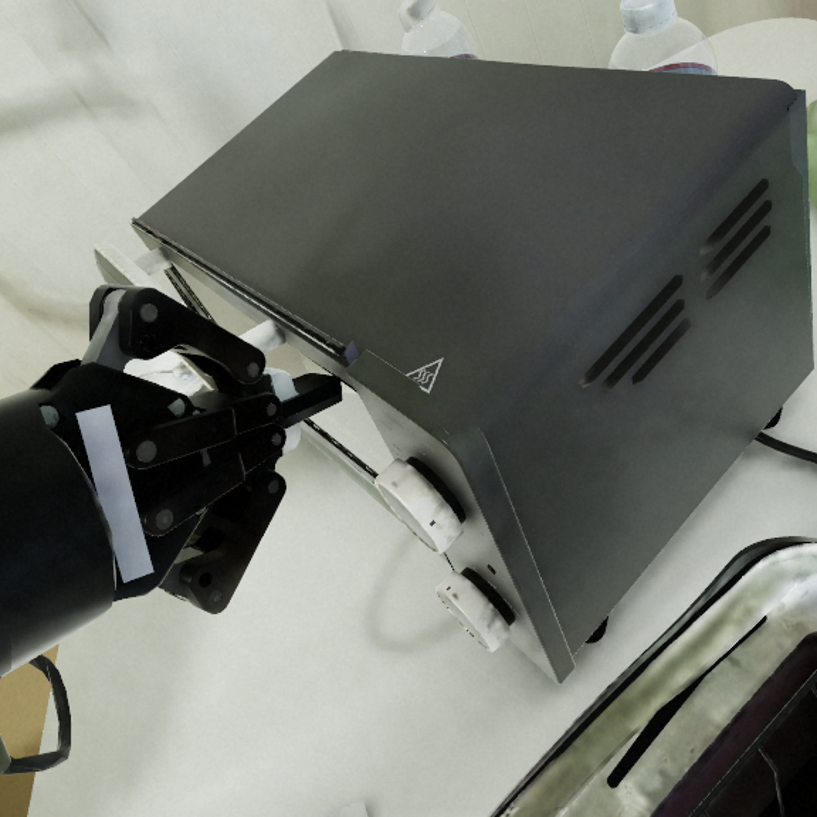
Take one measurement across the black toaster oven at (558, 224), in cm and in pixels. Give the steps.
Actual size ≈ 30.4 cm
Endpoints: (331, 460), (704, 73)
Size in pixels = √((704 − 331)² + (460 − 73)²) = 537 px
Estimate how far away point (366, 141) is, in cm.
39.5
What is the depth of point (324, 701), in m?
0.423
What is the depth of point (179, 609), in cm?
51.9
